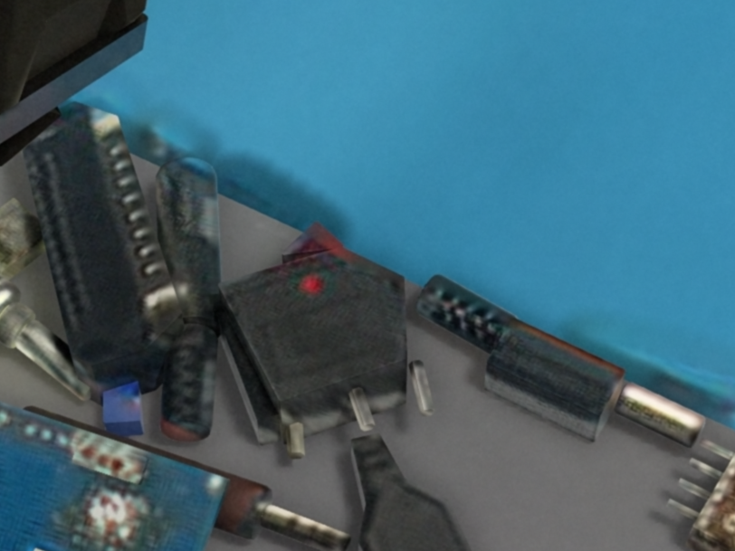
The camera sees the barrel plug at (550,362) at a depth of 295mm.
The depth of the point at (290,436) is 291mm.
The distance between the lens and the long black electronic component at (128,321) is 293mm.
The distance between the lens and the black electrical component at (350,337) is 290mm.
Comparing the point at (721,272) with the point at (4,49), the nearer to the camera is the point at (4,49).
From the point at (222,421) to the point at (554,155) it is 79mm.
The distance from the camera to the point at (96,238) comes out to 301mm.
